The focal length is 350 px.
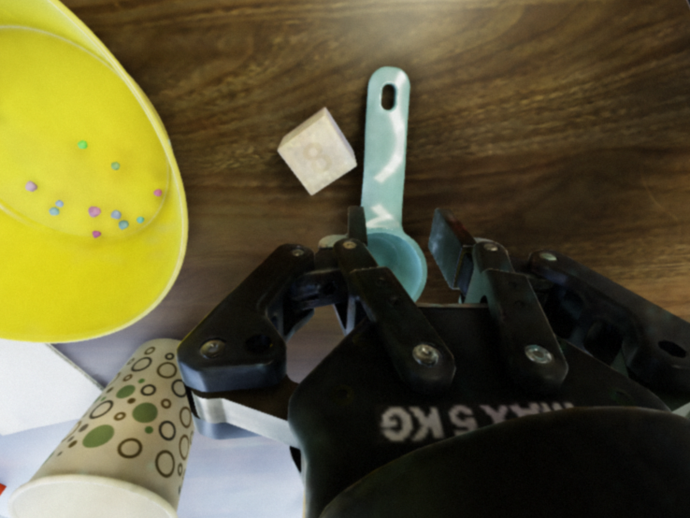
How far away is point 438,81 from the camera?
19.0 centimetres

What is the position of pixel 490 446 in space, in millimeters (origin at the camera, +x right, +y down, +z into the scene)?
(17, 22, 41)

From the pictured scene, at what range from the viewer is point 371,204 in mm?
199

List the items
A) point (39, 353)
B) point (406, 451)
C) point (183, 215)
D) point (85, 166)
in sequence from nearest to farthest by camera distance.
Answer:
1. point (406, 451)
2. point (183, 215)
3. point (85, 166)
4. point (39, 353)

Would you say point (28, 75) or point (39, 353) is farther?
point (39, 353)

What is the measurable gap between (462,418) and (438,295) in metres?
0.20

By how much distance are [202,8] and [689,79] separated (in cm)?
26.3

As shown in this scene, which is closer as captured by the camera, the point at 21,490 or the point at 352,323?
the point at 352,323

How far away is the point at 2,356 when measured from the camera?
0.902ft

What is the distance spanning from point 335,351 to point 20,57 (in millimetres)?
217

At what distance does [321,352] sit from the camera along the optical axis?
0.963ft

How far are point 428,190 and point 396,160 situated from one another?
0.04m

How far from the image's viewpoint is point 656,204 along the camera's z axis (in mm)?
235

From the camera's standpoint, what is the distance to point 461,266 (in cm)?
13.7

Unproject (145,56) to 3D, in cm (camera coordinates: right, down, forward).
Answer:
(-10.2, -10.4, 17.8)

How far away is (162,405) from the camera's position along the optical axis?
22.7 cm

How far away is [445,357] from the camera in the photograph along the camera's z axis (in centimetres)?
7.5
